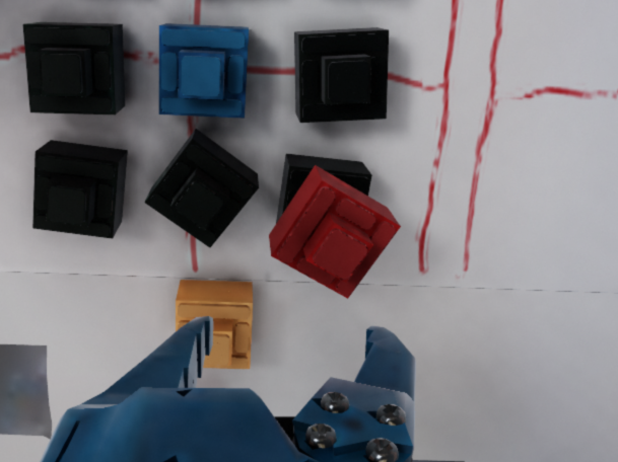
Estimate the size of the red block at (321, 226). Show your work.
Physical span ≈ 3.7 cm
Endpoints: (288, 204), (375, 262)
Span in the image = √((375 − 288)² + (262 − 204)²) = 105 px
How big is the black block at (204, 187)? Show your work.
Physical span ≈ 3.6 cm
Endpoints: (177, 225), (230, 153)
Span in the image = √((230 − 177)² + (225 − 153)²) = 89 px
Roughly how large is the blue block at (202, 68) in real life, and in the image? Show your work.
Physical span ≈ 3.2 cm
Endpoints: (200, 116), (204, 25)
Span in the image = √((204 − 200)² + (116 − 25)²) = 91 px
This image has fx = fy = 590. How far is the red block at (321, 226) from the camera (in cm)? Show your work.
Depth = focal length × physical span / span in the image = 590 × 3.7 / 105 = 20.8 cm
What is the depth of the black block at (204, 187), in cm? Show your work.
Depth = focal length × physical span / span in the image = 590 × 3.6 / 89 = 23.9 cm
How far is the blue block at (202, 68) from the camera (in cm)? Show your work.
Depth = focal length × physical span / span in the image = 590 × 3.2 / 91 = 20.7 cm
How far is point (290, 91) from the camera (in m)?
0.24
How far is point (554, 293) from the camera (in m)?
0.26
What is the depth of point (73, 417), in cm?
11.6
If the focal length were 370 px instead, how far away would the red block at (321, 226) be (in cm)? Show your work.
Depth = focal length × physical span / span in the image = 370 × 3.7 / 105 = 13.0 cm
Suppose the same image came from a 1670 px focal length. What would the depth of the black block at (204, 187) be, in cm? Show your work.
Depth = focal length × physical span / span in the image = 1670 × 3.6 / 89 = 67.6 cm
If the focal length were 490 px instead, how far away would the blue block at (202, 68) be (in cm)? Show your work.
Depth = focal length × physical span / span in the image = 490 × 3.2 / 91 = 17.2 cm
